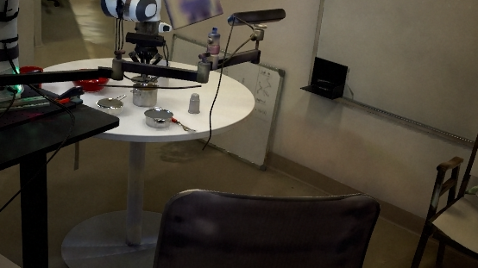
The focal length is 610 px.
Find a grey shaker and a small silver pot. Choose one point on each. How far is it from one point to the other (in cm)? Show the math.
Grey shaker: at (195, 99), depth ≈ 221.1 cm
Small silver pot: at (162, 116), depth ≈ 213.3 cm
Gap in the image plane ≈ 12.6 cm
Depth gap = 221.1 - 213.3 = 7.8 cm
Distance = √(gap in the image plane² + depth gap²) = √(12.6² + 7.8²) = 14.8 cm
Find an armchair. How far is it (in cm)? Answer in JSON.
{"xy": [470, 233], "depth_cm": 228.9}
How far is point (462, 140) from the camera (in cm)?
276.6
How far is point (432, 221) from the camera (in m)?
2.263
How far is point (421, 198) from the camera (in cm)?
297.8
